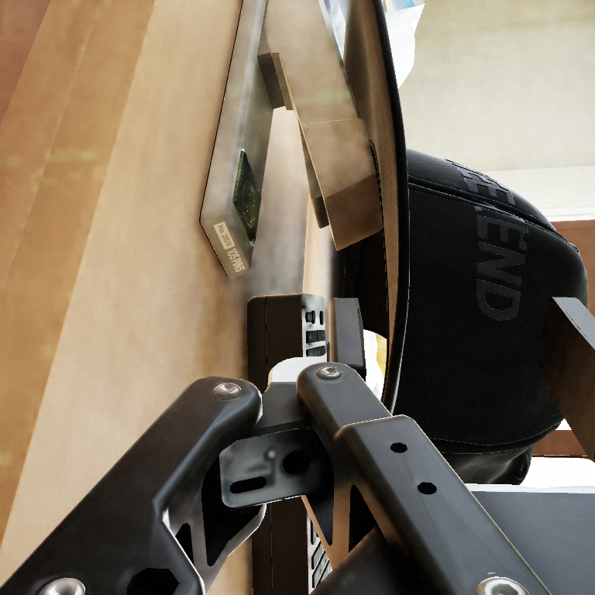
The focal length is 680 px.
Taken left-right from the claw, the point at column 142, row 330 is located 79 mm to the left.
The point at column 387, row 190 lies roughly 59 mm from the fingertips.
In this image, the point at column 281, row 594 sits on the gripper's left.
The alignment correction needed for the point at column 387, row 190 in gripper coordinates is 11 mm to the left and 22 mm up.
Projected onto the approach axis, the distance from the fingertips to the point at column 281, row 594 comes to 49 mm.
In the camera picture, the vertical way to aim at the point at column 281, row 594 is down.
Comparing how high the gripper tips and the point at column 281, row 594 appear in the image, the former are higher.
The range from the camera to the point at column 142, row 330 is 182 mm.
